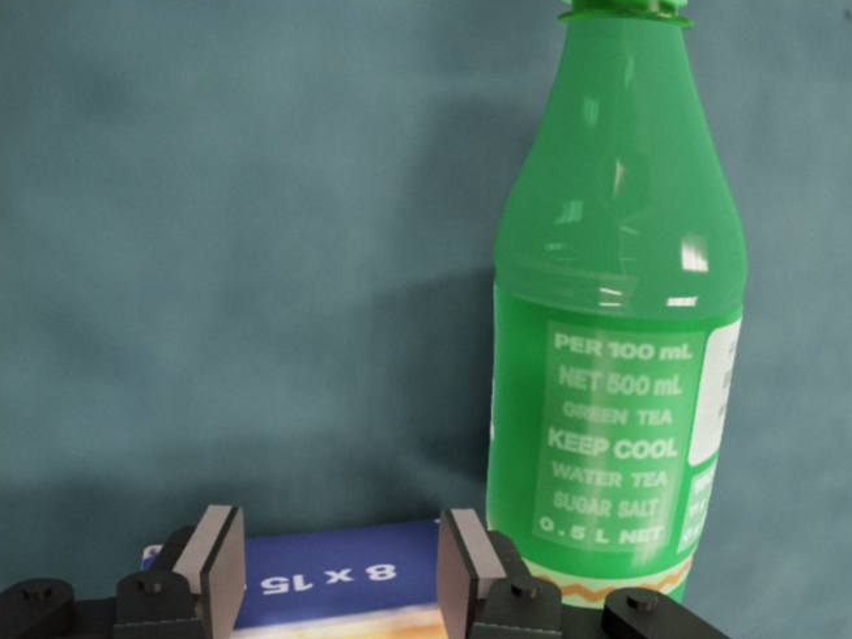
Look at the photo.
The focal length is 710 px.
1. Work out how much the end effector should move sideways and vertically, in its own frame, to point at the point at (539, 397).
right by 43 mm, up by 34 mm
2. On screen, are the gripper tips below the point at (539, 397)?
yes
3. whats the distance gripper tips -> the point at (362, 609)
around 29 mm
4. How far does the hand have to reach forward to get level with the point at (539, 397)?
around 8 mm
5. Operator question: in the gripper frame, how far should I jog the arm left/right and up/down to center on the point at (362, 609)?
right by 5 mm, down by 23 mm
